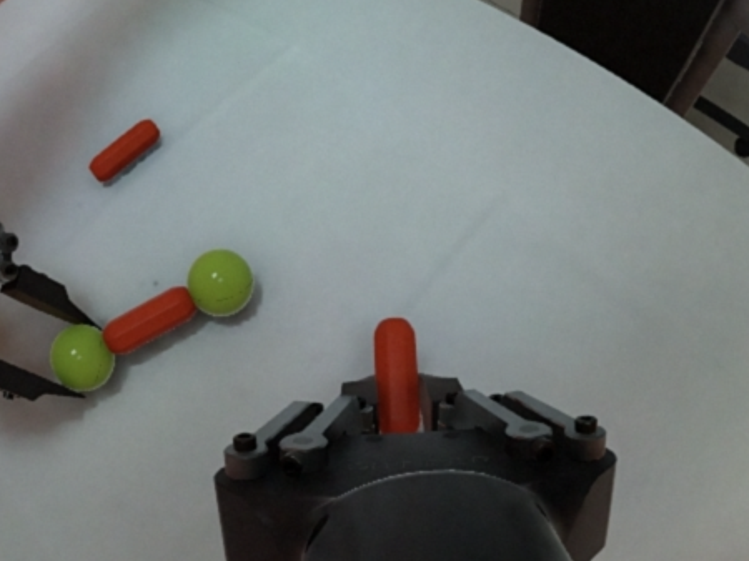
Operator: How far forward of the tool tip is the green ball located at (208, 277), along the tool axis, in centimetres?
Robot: 2.8
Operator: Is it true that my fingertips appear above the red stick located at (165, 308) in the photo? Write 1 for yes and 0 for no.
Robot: 0
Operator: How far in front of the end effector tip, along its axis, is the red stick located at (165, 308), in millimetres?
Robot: 27
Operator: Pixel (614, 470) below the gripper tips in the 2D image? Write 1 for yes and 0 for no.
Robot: 1
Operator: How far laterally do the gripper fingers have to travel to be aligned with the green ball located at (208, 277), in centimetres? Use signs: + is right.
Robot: -8.9
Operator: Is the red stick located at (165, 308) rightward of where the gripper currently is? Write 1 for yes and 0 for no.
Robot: 0
